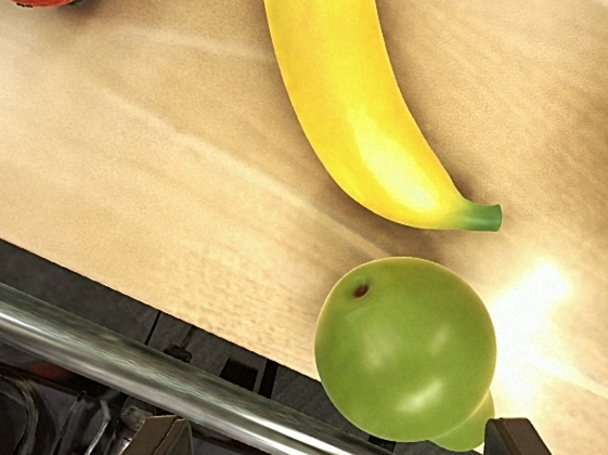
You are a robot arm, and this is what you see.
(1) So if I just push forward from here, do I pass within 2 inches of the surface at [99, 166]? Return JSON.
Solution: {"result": false}
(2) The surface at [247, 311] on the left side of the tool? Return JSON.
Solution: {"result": true}
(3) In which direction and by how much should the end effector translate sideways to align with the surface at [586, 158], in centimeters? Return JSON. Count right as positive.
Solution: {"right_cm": 9.9}
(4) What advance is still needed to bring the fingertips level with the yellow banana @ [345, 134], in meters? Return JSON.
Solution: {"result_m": 0.064}
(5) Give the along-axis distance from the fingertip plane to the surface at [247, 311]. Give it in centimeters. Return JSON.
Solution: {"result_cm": 10.0}
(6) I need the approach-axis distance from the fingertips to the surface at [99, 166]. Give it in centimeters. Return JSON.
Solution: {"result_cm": 9.6}
